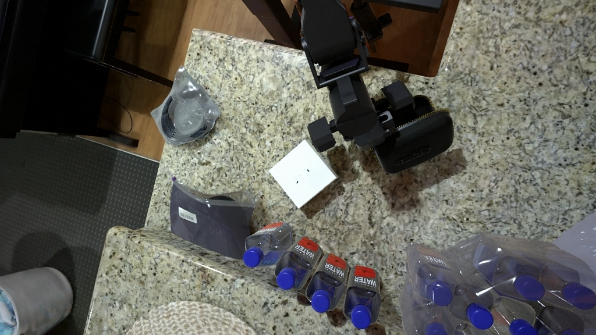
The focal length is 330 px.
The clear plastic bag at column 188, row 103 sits 28.5 inches from the camera.
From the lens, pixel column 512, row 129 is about 24.2 inches away.
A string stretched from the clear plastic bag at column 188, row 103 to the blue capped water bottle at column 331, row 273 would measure 18.6 inches.
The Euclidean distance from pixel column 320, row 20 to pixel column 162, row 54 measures 62.0 inches.
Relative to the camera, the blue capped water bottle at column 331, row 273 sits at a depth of 22.8 inches.
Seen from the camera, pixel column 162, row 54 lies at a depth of 68.3 inches.
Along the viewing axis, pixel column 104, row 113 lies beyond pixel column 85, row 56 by 22.9 inches.
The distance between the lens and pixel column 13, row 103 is 44.0 inches.
